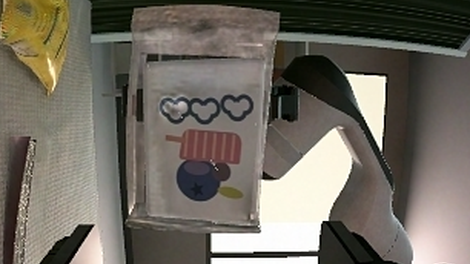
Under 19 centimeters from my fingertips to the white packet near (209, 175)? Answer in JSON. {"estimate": true}
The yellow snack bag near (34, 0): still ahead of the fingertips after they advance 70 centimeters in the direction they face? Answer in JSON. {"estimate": false}
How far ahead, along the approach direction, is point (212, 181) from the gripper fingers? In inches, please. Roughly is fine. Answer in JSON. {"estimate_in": 4}
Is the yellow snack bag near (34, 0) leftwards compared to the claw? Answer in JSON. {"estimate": true}
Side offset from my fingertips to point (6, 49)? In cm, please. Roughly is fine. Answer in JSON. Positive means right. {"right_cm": -26}
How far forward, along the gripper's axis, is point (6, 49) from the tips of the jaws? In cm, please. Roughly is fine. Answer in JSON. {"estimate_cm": 33}
